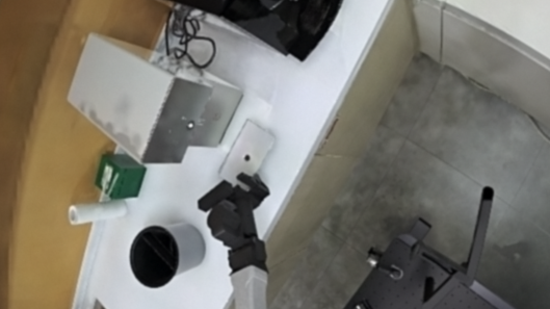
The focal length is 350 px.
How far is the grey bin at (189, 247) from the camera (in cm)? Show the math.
Real size ≈ 14.7 cm
Opposite edges: (172, 224), (194, 268)
Apparent size = √((194 − 172)² + (268 − 224)²) = 49 px
Depth = focal length × real size ÷ apparent size = 350 × 14.7 ÷ 49 = 105.0 cm
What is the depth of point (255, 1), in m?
0.627
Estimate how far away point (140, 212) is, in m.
1.180
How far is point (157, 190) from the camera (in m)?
1.134
